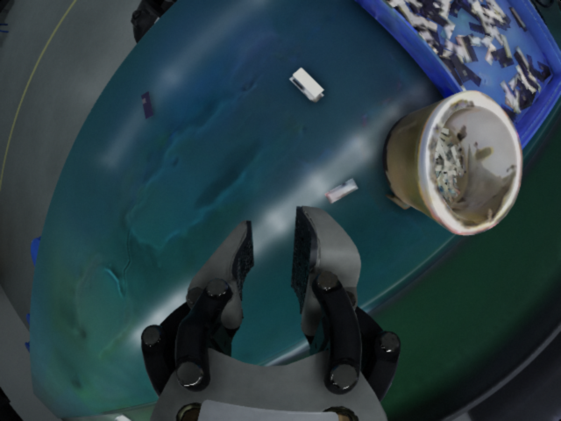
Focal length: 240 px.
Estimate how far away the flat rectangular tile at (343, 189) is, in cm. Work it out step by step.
Real size ≈ 3.3 cm
Edge pixels: (327, 199), (355, 183)
Apparent size = √((355 - 327)² + (199 - 183)²) = 32 px
Distance from the camera = focal length × real size / apparent size = 240 × 3.3 / 32 = 24.8 cm
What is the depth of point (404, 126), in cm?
17.8
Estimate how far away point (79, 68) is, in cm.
101.1
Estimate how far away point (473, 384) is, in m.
0.330
